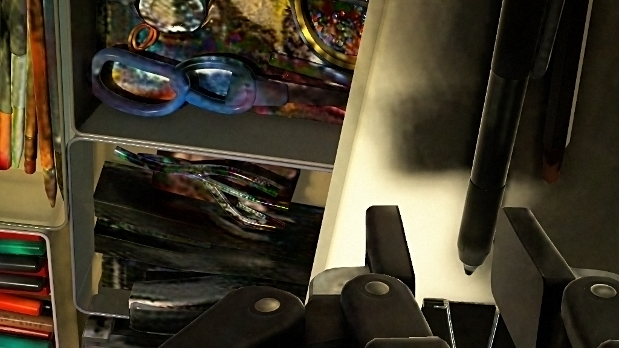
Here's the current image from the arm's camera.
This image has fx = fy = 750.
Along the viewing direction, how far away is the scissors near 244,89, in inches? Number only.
17
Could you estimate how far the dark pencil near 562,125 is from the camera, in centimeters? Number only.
24
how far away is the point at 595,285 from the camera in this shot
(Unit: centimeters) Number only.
13
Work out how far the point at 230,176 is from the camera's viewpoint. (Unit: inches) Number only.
18
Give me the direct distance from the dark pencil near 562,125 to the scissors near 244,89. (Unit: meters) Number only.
0.24
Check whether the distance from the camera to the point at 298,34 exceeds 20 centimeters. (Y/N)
Y
